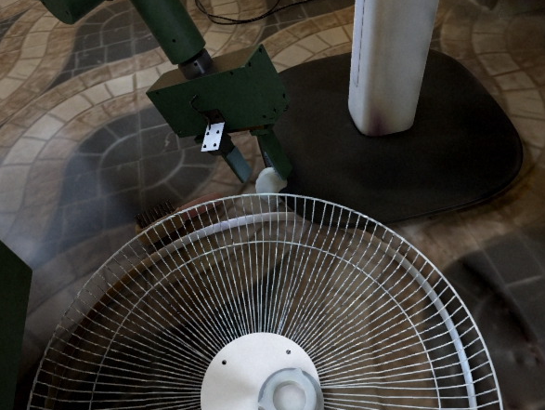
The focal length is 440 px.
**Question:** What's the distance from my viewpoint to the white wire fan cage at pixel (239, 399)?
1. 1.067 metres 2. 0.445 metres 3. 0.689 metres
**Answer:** 2

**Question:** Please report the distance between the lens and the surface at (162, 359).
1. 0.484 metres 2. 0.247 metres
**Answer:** 1

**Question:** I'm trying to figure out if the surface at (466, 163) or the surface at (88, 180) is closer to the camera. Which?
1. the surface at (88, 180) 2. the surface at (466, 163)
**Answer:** 2

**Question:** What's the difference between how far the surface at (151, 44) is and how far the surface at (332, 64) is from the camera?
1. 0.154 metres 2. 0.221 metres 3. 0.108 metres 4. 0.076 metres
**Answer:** 1

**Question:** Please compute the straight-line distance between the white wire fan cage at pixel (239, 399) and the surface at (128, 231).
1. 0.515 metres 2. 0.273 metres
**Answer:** 2

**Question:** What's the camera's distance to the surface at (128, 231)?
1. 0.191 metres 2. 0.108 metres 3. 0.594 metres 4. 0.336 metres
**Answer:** 3

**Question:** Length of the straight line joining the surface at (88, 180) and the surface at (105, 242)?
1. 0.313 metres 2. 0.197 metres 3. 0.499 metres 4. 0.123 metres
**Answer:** 4

